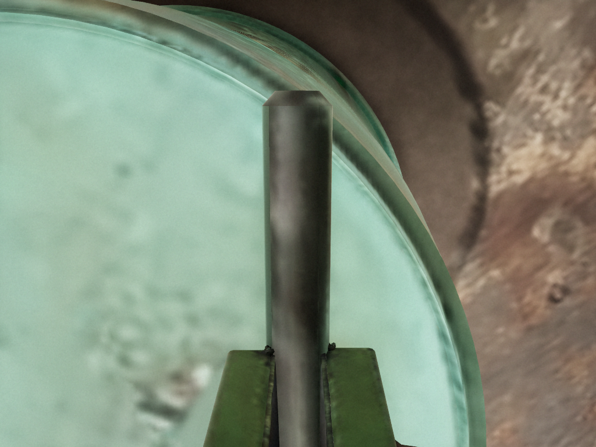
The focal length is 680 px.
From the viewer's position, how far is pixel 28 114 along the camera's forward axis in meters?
0.128

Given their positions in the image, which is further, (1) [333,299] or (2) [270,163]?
(1) [333,299]

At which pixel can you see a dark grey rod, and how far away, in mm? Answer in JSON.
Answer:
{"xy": [300, 194], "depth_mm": 88}

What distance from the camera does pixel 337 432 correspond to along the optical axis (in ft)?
0.234

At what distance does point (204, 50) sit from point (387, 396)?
0.079 metres

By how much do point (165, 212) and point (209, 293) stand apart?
18 millimetres

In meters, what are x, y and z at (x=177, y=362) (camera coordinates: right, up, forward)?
(-0.024, -0.028, 0.138)

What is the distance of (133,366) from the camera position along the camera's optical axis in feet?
0.451

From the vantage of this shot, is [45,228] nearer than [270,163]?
No

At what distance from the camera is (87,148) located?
0.426 ft

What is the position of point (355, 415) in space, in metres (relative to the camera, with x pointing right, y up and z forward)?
(0.006, -0.021, 0.075)

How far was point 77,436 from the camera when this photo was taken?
5.50 inches

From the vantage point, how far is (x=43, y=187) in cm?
13.1

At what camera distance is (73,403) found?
0.139m

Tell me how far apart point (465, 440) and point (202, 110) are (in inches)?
3.38

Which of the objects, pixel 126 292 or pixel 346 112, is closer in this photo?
pixel 126 292

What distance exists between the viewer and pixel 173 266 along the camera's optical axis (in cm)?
13.4
